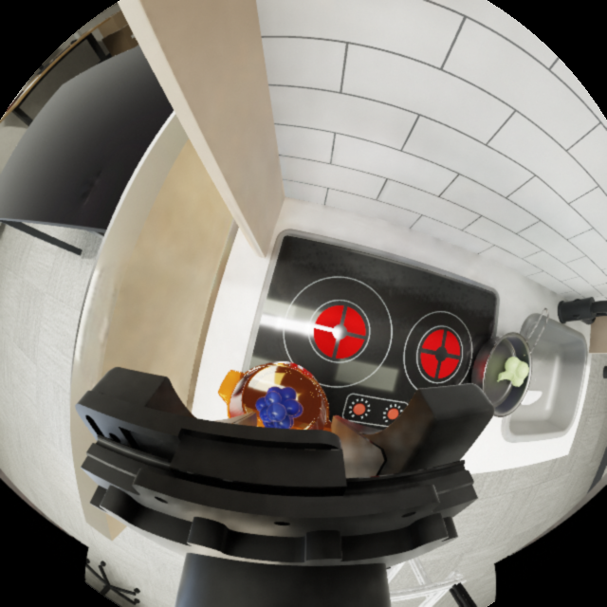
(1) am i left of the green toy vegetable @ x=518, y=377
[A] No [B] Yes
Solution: B
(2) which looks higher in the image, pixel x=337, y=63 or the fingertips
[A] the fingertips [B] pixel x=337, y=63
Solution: B
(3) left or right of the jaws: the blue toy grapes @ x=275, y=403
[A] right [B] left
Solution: B
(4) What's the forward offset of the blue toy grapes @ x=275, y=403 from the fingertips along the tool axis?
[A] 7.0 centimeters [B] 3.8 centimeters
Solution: B
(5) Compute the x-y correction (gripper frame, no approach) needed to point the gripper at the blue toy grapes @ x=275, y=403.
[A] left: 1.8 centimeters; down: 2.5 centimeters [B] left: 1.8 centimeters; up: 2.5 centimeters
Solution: A
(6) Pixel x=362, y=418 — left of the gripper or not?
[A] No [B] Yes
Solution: A
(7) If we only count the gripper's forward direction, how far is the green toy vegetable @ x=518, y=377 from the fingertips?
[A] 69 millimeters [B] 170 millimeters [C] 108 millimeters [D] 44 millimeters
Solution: D
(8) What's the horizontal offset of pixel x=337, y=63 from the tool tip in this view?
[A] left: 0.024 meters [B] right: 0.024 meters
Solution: B
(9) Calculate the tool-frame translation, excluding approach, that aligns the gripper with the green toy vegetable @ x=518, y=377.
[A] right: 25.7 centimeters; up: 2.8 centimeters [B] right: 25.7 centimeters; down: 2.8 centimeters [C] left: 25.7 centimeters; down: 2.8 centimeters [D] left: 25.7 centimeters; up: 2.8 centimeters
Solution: B
